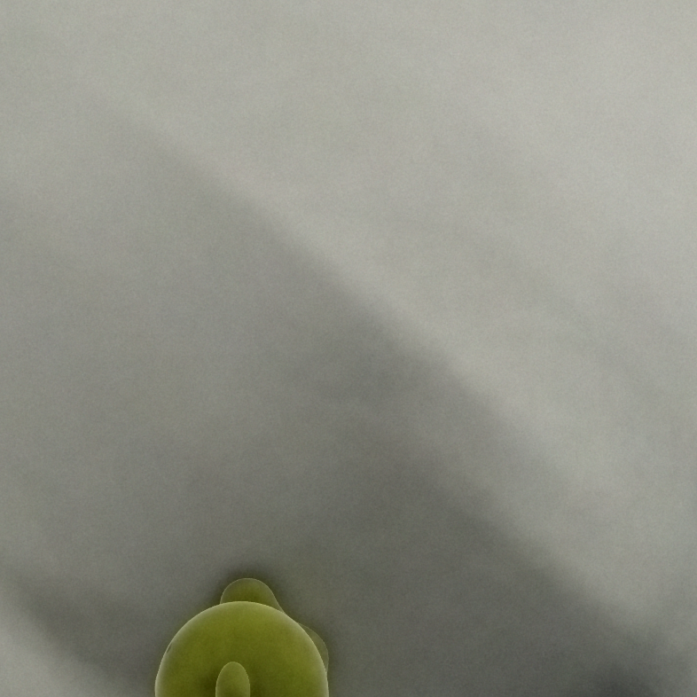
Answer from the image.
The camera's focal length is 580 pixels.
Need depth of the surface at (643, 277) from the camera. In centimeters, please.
20.0
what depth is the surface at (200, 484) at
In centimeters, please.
17.1
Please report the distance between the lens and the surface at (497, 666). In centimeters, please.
17.6
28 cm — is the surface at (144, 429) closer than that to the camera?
Yes
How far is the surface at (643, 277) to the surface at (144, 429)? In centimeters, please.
18.4
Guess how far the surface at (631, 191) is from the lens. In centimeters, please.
20.3
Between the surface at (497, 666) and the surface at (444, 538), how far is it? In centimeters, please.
5.3
